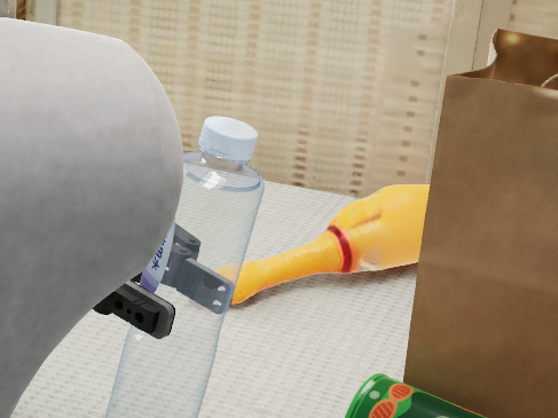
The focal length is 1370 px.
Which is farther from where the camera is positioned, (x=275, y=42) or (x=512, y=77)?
(x=275, y=42)

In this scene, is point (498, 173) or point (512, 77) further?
point (512, 77)

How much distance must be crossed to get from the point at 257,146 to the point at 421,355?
1.837 feet

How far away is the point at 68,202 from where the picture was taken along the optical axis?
472mm

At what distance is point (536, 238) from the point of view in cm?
91.1

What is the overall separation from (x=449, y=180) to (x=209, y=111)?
598 mm

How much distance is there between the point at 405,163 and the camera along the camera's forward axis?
147.7cm

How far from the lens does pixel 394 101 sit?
145.1cm

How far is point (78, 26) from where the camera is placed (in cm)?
145.4

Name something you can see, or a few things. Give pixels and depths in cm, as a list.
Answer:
- clear water bottle (180,360): 81.4 cm

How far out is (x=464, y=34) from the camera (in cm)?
141.2

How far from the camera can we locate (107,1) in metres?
1.440

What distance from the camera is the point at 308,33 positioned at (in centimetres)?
143.2

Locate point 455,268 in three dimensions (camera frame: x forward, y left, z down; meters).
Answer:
(0.935, -0.121, 0.041)

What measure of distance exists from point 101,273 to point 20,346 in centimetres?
3.9

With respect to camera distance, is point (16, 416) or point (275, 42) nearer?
point (16, 416)

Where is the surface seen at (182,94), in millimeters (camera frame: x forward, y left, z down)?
(1471, 103, -123)

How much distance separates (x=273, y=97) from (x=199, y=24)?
0.110 m
